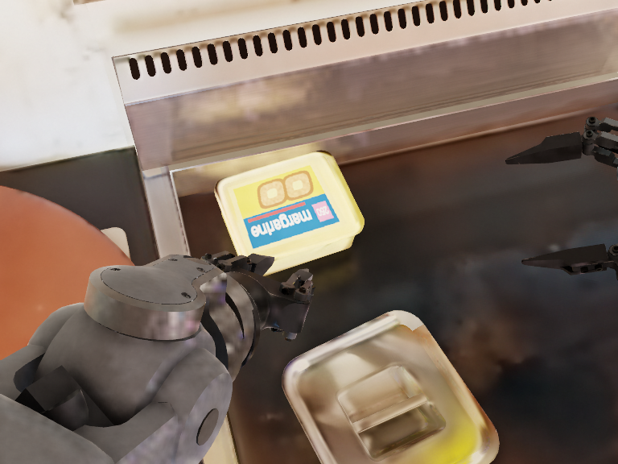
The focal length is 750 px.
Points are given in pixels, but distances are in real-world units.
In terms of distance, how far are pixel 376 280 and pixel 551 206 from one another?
0.220m

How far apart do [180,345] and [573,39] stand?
0.649 metres

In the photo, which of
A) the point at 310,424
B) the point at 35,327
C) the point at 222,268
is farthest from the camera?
the point at 35,327

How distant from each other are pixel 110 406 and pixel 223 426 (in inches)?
14.42

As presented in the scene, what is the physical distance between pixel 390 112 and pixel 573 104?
0.720 ft

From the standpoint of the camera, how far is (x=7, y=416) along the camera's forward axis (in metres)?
0.287

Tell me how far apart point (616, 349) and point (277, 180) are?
382 mm

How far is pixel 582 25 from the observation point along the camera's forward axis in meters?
0.811

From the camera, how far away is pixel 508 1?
2.575 feet

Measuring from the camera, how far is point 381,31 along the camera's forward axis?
2.482ft

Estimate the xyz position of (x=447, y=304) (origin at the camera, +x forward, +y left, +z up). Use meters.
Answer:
(0.766, -0.141, -0.075)

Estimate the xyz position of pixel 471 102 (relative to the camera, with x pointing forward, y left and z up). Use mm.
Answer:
(881, -192, 152)

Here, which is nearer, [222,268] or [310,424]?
[222,268]

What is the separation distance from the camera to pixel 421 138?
0.849m

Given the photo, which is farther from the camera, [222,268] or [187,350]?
[222,268]

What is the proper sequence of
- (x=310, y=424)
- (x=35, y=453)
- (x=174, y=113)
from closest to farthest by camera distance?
(x=35, y=453)
(x=310, y=424)
(x=174, y=113)

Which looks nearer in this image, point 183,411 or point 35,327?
point 183,411

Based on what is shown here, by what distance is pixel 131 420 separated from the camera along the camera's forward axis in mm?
326

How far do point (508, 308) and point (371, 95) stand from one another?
26.9 cm

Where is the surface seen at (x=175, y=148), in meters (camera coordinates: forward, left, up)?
(0.798, 0.142, 0.089)

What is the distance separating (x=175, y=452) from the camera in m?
0.344

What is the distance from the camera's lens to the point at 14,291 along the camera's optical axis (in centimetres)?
82.4

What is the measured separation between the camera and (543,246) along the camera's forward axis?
803mm
